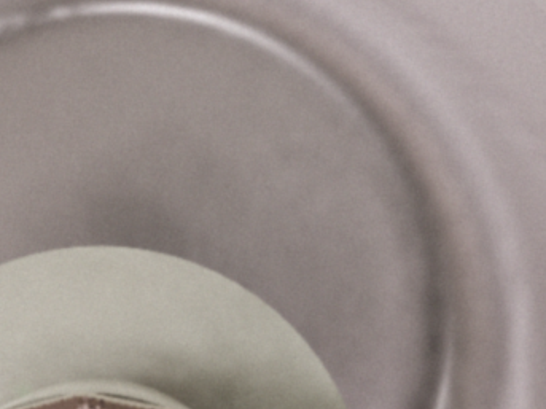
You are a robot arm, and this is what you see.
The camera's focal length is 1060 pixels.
From the lens, the spot at pixel (11, 266) is about 145 mm away.
Taking depth into account, the spot at pixel (96, 303) and the spot at pixel (328, 395) are 35 mm apart.
The spot at pixel (144, 296) has a depth from the camera of 146 mm.
The spot at pixel (206, 280) has a depth from the camera of 148 mm.
By my estimate, the spot at pixel (29, 292) is 144 mm from the camera.
The distance between the lens and the spot at pixel (300, 341) is 150 mm.
